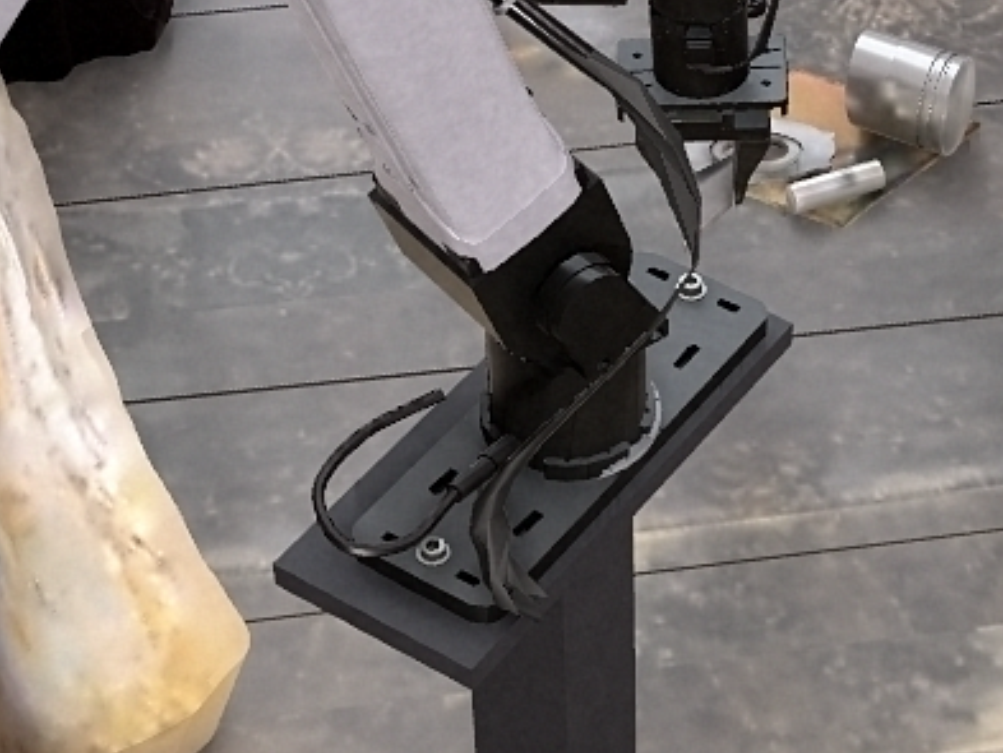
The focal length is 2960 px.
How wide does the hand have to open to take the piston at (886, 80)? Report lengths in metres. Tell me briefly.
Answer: 0.09 m or so.
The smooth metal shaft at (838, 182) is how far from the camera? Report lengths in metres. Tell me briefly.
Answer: It's roughly 1.97 m from the lens.
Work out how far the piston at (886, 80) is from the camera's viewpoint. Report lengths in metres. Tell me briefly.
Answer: Close to 1.99 m.
